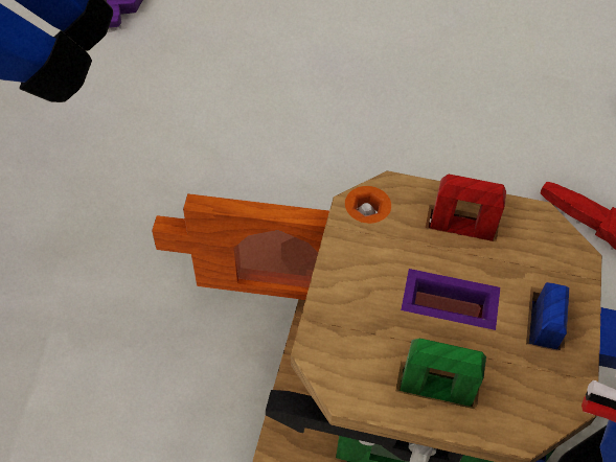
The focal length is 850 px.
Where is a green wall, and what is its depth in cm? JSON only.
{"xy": [463, 367], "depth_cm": 22.0}
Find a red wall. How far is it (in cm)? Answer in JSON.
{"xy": [495, 209], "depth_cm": 25.6}
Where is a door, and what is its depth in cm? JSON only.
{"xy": [281, 259], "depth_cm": 30.4}
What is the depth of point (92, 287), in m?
0.35
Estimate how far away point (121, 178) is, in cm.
38.9
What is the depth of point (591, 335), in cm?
24.9
